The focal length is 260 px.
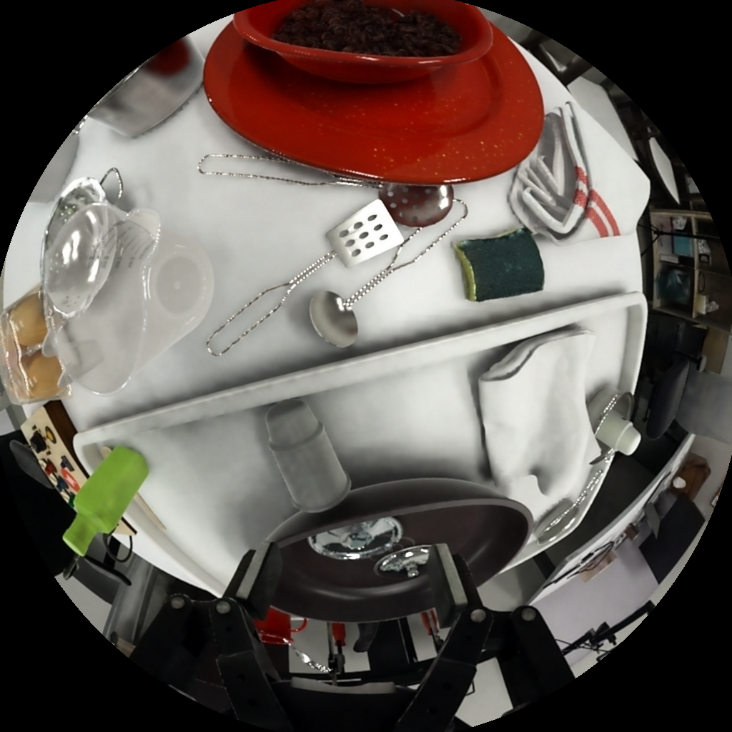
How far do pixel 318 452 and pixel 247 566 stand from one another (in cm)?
8.0

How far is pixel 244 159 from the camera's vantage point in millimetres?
116

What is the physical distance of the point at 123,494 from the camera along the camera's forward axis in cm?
12.9

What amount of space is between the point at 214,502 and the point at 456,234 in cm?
30.6

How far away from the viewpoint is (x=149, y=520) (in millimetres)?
196

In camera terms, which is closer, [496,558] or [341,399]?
[341,399]

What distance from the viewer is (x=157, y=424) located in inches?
5.37

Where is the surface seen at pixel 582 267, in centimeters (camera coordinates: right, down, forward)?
(20.2, -9.2, 17.1)

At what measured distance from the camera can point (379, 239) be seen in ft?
0.486

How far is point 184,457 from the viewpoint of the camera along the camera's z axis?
176mm

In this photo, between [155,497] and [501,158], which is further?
[155,497]

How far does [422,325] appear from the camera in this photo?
171 millimetres

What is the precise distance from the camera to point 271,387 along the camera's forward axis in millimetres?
140

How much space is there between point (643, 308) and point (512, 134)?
0.776 ft

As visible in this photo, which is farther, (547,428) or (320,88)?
(547,428)

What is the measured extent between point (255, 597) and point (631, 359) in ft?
1.323

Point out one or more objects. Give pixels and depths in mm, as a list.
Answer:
- red striped towel [605,201]: 107 mm
- white tea towel [533,428]: 182 mm
- clear measuring jug [129,317]: 117 mm
- container [315,485]: 149 mm
- small slotted turner [378,247]: 144 mm

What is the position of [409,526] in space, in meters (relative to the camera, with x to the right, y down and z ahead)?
(0.046, 0.168, 0.233)
